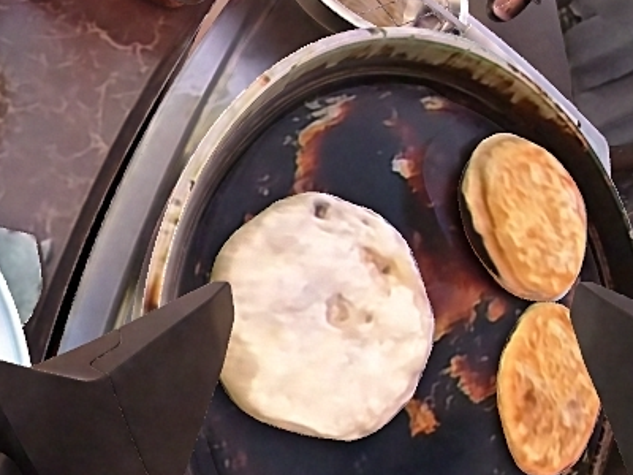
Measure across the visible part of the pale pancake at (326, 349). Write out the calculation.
True size ≈ 16.9 cm
Edges: (311, 193), (335, 438)
Size in pixels = sqrt((335 - 311)^2 + (438 - 193)^2) = 246 px
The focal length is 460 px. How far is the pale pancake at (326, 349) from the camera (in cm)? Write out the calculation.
Distance from the camera = focal length * true size / size in pixels = 460 * 16.9 / 246 = 31.6 cm
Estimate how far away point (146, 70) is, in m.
0.30
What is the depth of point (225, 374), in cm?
26.9
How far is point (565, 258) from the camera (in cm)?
45.5
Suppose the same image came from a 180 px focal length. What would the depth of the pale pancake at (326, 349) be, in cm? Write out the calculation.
Distance from the camera = focal length * true size / size in pixels = 180 * 16.9 / 246 = 12.4 cm
